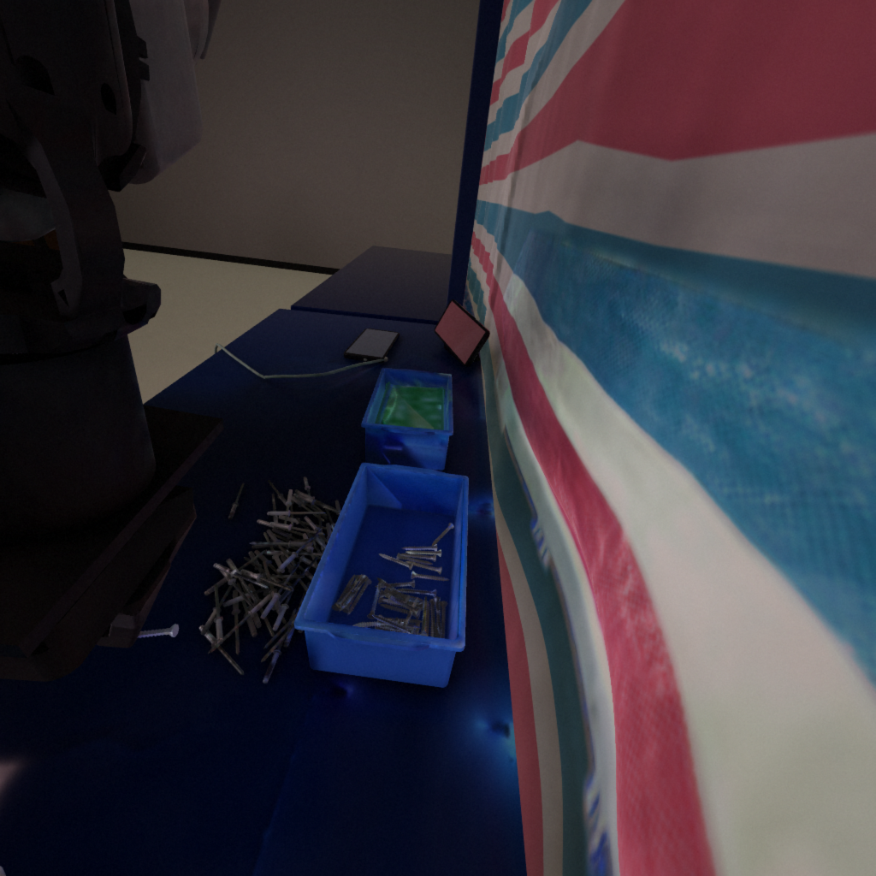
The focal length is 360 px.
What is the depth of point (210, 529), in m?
0.303
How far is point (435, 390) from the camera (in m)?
0.474
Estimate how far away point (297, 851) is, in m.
0.164
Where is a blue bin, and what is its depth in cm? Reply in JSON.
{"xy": [334, 645], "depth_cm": 20.8}
